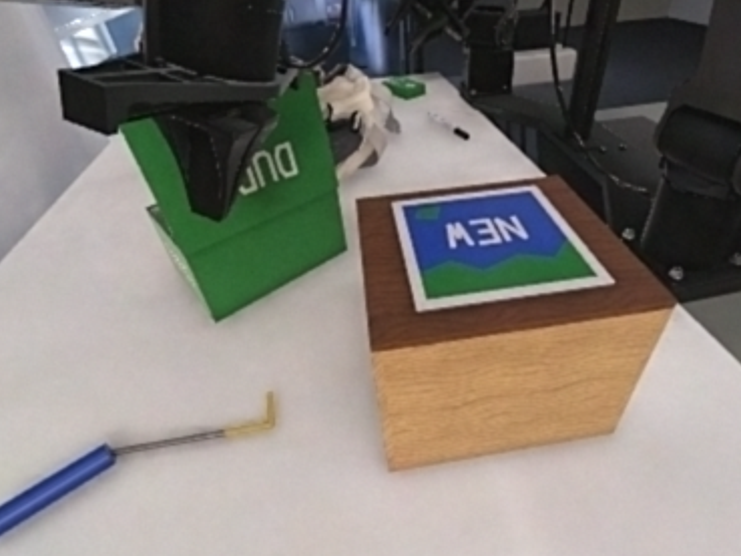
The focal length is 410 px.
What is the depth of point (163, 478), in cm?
30.0
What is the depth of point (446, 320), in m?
0.22
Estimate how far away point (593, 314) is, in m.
0.22
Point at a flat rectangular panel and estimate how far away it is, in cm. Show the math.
Pixel: (434, 239)
Endpoints: (403, 258), (574, 234)
Size in the image = sqrt((574 - 403)^2 + (258 - 234)^2) = 173 px
True size: about 11.4 cm
Distance from the camera = focal length * true size / size in the image = 410 * 11.4 / 173 = 27.0 cm
